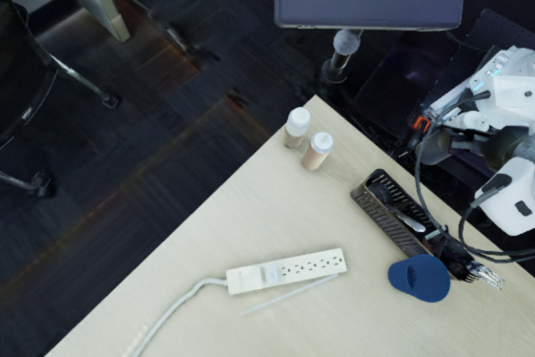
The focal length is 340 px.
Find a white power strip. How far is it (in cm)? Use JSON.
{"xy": [255, 273], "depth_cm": 71.9}
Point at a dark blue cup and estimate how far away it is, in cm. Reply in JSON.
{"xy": [413, 279], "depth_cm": 75.1}
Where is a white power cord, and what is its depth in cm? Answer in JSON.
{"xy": [135, 354], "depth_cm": 67.8}
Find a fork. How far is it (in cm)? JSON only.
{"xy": [476, 268], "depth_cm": 66.0}
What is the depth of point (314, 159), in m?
0.761
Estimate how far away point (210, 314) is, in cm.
71.7
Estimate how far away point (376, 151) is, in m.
0.870
